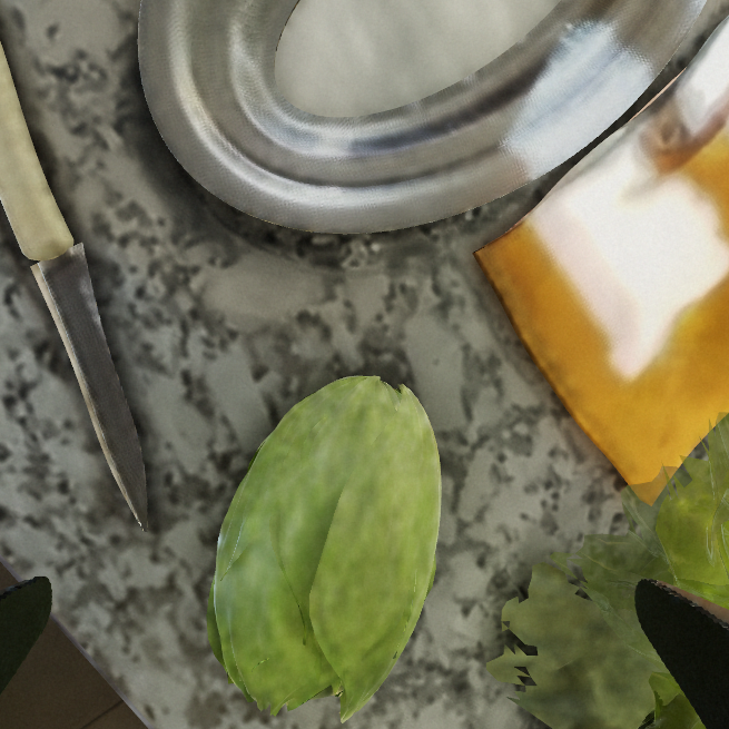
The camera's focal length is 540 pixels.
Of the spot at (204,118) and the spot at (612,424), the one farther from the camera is the spot at (612,424).
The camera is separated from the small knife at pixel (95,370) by 0.181 m.
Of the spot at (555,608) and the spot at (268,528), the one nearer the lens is the spot at (268,528).
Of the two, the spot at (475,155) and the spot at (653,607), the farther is the spot at (475,155).
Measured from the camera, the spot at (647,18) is 0.192 m away.
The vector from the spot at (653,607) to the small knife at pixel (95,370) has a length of 0.171 m.
